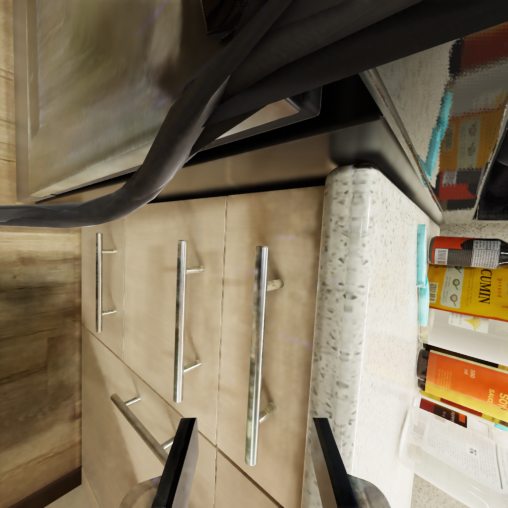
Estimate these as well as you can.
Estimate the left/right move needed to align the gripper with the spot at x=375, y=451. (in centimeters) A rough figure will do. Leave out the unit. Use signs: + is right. 12
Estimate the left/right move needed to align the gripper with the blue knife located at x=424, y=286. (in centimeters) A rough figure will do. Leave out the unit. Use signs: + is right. 25
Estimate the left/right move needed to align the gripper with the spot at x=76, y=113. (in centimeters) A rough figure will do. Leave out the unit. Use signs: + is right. -18
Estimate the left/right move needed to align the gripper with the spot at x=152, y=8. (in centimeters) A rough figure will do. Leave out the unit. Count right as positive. -6
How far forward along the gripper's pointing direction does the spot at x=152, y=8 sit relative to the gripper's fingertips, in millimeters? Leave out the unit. 59
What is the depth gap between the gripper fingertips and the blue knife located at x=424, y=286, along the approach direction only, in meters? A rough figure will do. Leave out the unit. 0.23
